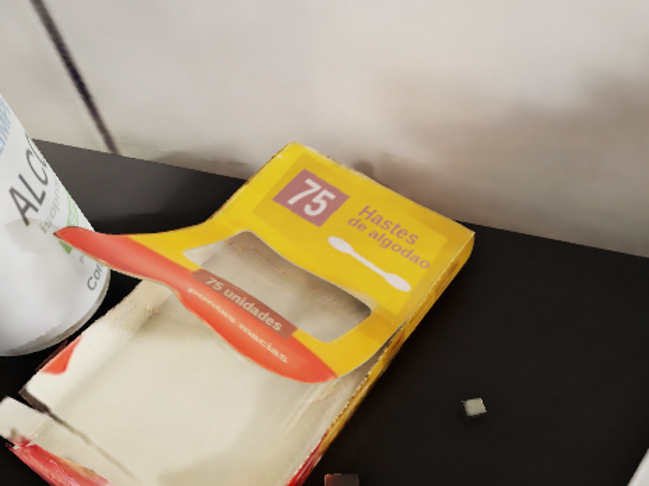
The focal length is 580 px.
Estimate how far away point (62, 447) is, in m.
0.187
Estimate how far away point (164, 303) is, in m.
0.214
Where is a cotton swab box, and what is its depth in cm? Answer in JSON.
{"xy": [147, 437], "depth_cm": 18.8}
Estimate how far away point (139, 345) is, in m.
0.205
